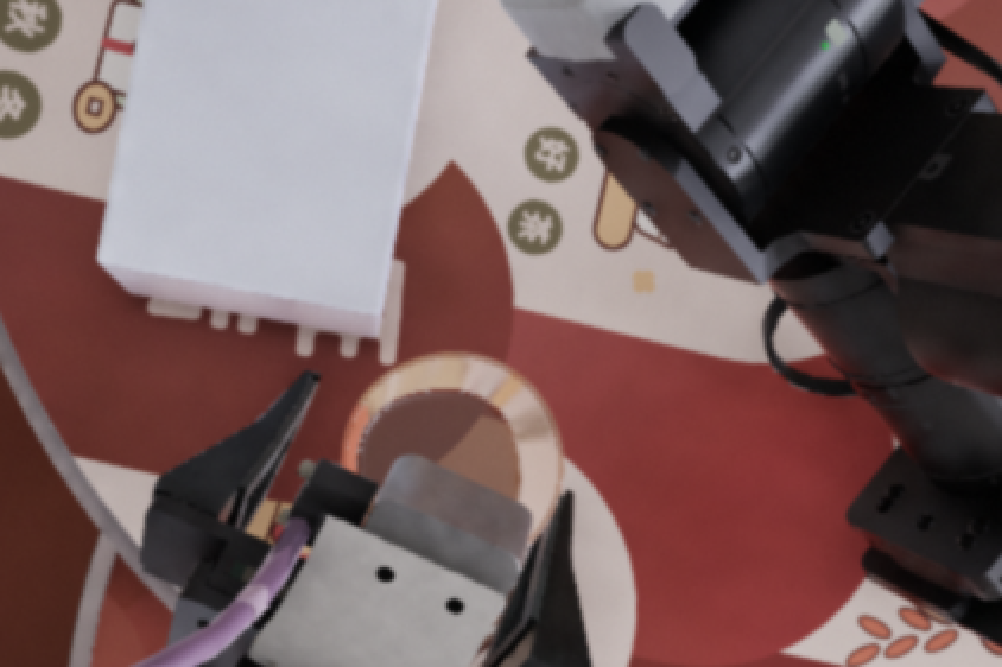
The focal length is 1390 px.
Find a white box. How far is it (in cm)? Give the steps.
Pixel: (243, 72)
Edge pixels: (130, 68), (415, 119)
Span in the image = sqrt((415 - 130)^2 + (119 - 68)^2) = 290 px
Actual span ≈ 9.1 cm
Distance = focal length * actual span / span in the image = 1390 * 9.1 / 290 = 43.6 cm
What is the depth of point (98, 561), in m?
0.55
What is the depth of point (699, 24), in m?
0.33
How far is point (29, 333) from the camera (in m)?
0.50
